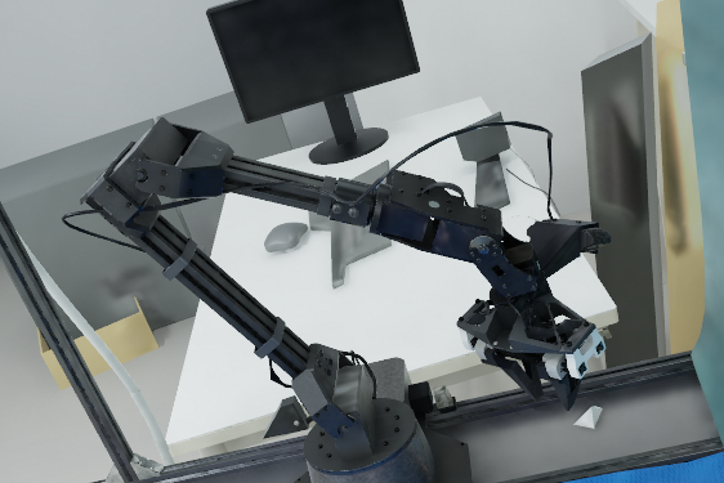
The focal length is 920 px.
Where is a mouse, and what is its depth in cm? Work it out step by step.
Pixel: (282, 233)
Edges: (265, 240), (305, 232)
Span in pixels = sqrt((305 - 265)^2 + (240 - 232)^2) = 41 px
Actual span: about 8.0 cm
Distance = focal length * actual span / span in pixels = 920 * 8.0 / 41 = 179.5 cm
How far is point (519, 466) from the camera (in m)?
1.016
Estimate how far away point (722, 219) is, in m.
0.885
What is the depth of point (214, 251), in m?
1.865
